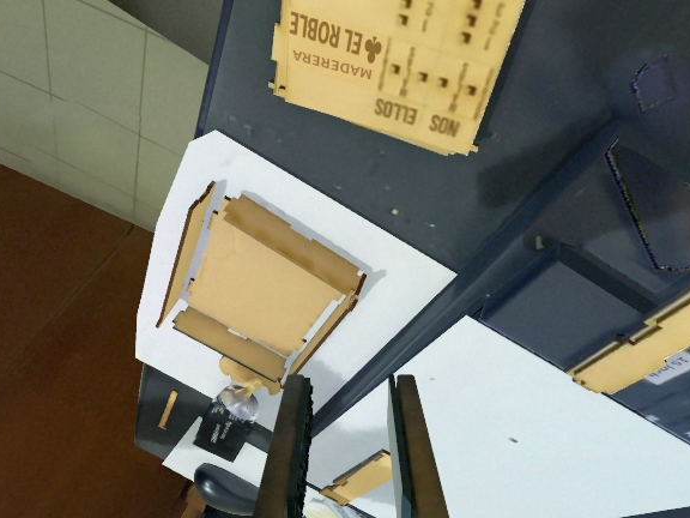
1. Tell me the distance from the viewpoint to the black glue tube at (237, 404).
0.423 m
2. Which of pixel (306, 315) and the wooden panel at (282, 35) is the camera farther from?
pixel (306, 315)
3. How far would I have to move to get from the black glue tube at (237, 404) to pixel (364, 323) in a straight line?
0.162 m
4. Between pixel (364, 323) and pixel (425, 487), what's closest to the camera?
pixel (425, 487)
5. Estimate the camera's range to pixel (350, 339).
0.342 m
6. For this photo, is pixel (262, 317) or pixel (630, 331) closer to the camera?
pixel (630, 331)
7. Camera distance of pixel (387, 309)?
0.309 m
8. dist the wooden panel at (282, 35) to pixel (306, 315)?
0.182 m
